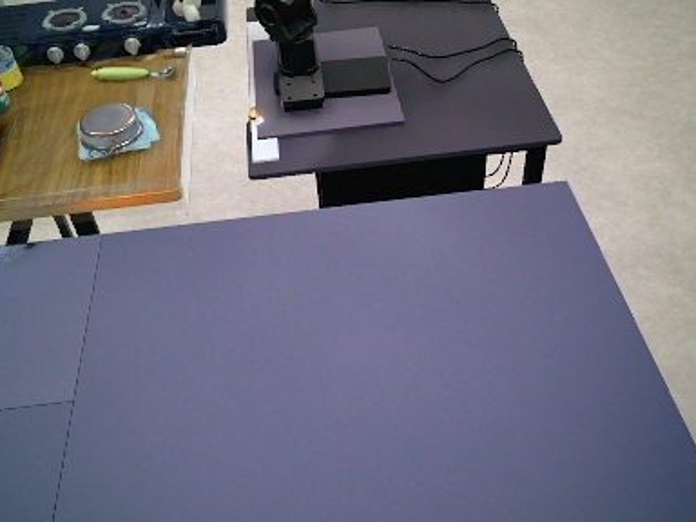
the light blue cloth located at (147, 140) or the point at (200, 214) nearer camera:
light blue cloth located at (147, 140)
Distance (the light blue cloth located at (147, 140), the silver metal pot located at (109, 131)) (metres):
0.06
range to the point at (626, 171) (metres):
2.13
larger camera distance the point at (51, 49) or the silver metal pot located at (109, 131):
point at (51, 49)
the utensil located at (107, 73) or the point at (657, 145) in front:
utensil located at (107, 73)
